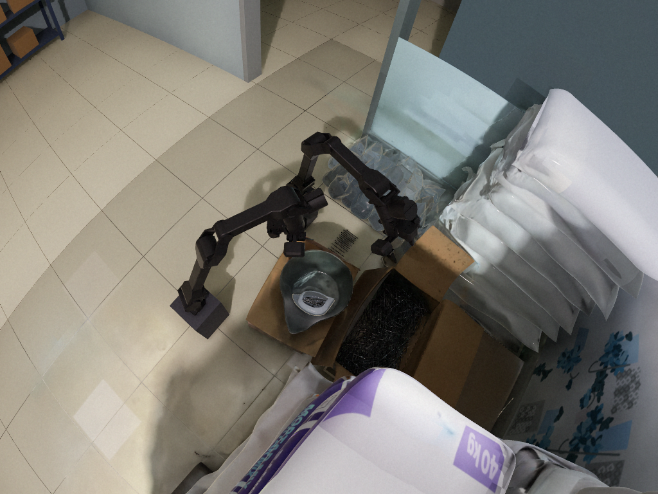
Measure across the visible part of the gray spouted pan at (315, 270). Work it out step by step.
Physical size ≈ 25.1 cm
Edge pixels: (283, 301), (349, 269)
Apparent size = sqrt((349 - 283)^2 + (301 - 269)^2) = 73 px
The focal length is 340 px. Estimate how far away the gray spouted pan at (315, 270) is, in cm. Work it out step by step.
Distance from the camera = focal length * physical size / apparent size = 340 * 25.1 / 73 = 116.9 cm
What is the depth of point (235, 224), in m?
0.82
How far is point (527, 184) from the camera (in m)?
0.80
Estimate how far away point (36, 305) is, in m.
1.20
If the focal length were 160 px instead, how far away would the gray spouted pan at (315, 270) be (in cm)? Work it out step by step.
Distance from the camera = focal length * physical size / apparent size = 160 * 25.1 / 73 = 55.0 cm
